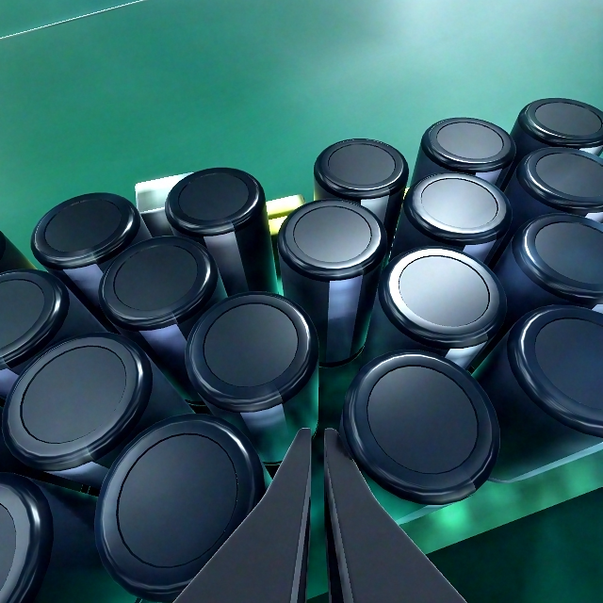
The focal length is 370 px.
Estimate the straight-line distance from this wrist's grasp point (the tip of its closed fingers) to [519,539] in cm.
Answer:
8.4

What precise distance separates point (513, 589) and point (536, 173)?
138mm

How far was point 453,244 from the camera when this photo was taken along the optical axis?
11.7 centimetres

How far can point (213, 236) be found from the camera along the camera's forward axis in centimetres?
12.2

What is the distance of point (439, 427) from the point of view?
0.273 ft

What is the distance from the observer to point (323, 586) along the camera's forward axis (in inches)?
4.68

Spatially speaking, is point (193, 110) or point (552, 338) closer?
point (552, 338)

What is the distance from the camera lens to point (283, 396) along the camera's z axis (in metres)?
0.089

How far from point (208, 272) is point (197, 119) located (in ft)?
0.732

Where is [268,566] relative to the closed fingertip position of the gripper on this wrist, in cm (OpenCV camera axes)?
(-0.9, -0.4, -5.3)

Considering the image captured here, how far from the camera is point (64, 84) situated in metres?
0.323

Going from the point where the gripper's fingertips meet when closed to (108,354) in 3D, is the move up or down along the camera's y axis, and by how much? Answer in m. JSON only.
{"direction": "up", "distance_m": 0.027}

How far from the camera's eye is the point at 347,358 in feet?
0.512

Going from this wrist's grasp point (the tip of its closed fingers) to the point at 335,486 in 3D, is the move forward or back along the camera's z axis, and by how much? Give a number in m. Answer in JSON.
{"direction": "back", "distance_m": 0.033}

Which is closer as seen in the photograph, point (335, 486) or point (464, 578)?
point (335, 486)

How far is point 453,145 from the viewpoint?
0.143 metres

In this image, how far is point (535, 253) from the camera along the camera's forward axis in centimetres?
11.0

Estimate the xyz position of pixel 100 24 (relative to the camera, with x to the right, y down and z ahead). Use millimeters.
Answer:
(-214, -295, 397)

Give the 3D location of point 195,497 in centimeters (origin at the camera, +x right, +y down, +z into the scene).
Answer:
(-2.2, 4.0, 7.7)

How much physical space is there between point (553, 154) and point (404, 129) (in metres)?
0.148

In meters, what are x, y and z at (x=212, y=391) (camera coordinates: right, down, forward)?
(-0.021, 0.022, 0.090)

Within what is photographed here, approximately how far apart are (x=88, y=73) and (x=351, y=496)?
1.338 ft

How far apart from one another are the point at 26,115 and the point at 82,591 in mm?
343

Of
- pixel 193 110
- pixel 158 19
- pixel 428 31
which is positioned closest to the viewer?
pixel 193 110

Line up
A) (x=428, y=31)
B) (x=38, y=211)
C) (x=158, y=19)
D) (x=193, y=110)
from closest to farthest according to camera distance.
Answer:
(x=38, y=211) < (x=193, y=110) < (x=428, y=31) < (x=158, y=19)

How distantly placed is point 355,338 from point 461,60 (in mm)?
309
